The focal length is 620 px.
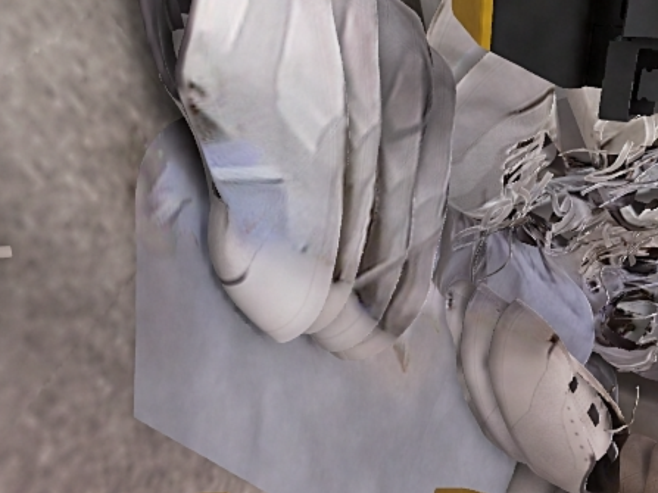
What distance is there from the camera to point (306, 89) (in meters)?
0.31

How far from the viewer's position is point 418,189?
39.4 cm

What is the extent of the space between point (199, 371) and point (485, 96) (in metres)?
0.33

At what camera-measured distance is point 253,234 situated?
13.51 inches

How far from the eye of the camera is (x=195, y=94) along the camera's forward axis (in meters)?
0.30

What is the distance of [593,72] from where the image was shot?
220mm

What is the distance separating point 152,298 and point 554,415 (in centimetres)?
44.0

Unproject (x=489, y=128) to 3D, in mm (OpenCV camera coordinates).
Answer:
(139, -101, 553)

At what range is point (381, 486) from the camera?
51.7 cm

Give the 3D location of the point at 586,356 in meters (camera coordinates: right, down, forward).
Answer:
(0.338, 0.147, 0.809)

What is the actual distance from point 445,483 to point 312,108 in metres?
0.44

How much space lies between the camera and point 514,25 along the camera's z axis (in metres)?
0.23

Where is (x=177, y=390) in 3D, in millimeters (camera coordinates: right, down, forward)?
(-86, 82, 348)

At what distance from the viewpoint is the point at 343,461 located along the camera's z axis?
475 mm

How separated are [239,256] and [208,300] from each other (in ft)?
0.14

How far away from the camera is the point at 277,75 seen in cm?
30.3

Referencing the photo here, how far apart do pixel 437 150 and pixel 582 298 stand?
51.2 centimetres

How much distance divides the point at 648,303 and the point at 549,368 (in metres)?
0.38
